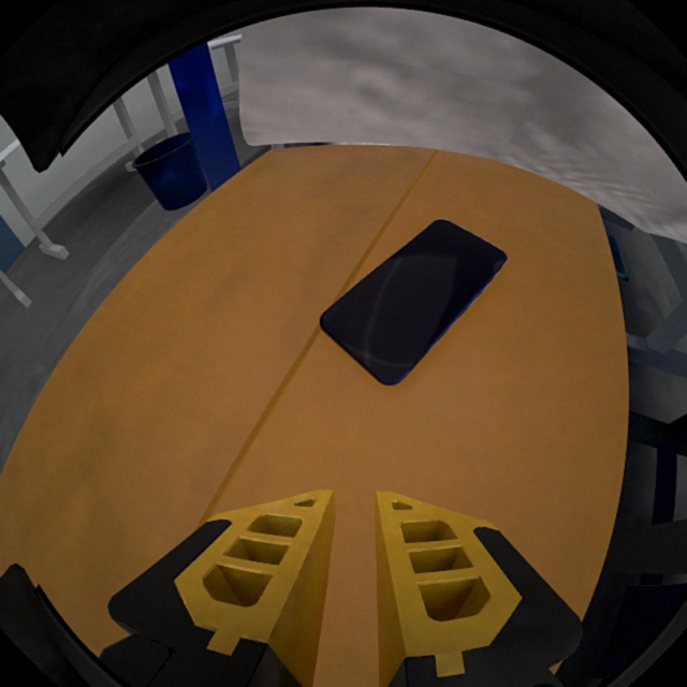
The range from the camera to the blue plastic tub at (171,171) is 1059mm.
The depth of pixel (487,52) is 118mm.
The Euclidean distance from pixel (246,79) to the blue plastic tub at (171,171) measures 1215mm.
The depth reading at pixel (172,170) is 1058mm.
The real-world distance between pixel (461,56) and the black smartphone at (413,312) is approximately 196mm.
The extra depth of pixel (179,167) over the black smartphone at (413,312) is 856mm.
